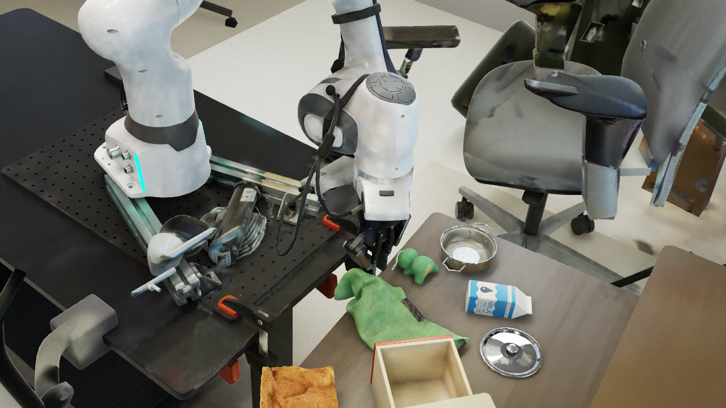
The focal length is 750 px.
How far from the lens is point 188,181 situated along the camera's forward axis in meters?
1.324

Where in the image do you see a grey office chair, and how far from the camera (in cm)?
(564, 107), 159.2 cm

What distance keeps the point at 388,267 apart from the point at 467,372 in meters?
0.249

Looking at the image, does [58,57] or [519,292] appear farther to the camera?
[58,57]

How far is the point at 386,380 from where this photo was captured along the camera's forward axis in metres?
1.013

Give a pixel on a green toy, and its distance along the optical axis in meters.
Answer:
[412,263], 1.291 meters

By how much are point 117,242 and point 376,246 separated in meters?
0.457

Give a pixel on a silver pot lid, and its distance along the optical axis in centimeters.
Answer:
(518, 362), 115.9 centimeters

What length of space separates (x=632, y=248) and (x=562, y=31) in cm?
79.6

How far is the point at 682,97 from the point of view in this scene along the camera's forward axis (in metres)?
1.815

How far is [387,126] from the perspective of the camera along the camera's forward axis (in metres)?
1.018

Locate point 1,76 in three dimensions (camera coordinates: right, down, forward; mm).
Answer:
(-817, -290, 1703)

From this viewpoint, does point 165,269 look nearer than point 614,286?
Yes

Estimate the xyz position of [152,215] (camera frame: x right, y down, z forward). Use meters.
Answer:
(-0.360, 0.020, 1.290)

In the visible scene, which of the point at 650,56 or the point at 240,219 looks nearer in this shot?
the point at 240,219

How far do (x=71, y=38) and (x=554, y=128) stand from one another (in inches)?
49.46

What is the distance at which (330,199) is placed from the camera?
1.435 meters

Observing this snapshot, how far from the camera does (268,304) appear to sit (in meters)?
1.220

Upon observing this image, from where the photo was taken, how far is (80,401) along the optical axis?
5.168 feet

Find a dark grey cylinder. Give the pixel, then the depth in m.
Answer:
(218, 218), 1.295 m

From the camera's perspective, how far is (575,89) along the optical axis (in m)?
1.634
